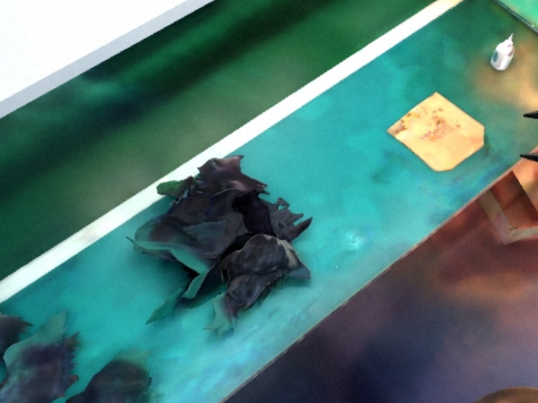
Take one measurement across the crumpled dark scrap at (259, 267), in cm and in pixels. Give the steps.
Real size: about 14.1 cm
Opposite edges: (227, 282), (296, 251)
Apparent size = sqrt((296 - 227)^2 + (282 - 251)^2) = 76 px
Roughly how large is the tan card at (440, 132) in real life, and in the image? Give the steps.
Real size: about 16.1 cm
Opposite edges: (412, 109), (468, 156)
Apparent size = sqrt((468 - 412)^2 + (156 - 109)^2) = 73 px
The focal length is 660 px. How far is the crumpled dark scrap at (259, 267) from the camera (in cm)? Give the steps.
Depth = focal length * real size / apparent size = 660 * 14.1 / 76 = 122.4 cm
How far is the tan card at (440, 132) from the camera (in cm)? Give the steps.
Depth = focal length * real size / apparent size = 660 * 16.1 / 73 = 145.6 cm
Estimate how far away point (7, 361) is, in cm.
115.1
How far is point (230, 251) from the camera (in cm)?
125.6
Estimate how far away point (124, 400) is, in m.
1.10
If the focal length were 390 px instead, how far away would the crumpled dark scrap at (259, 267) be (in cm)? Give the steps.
Depth = focal length * real size / apparent size = 390 * 14.1 / 76 = 72.4 cm
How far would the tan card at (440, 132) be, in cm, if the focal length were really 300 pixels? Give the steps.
Depth = focal length * real size / apparent size = 300 * 16.1 / 73 = 66.2 cm
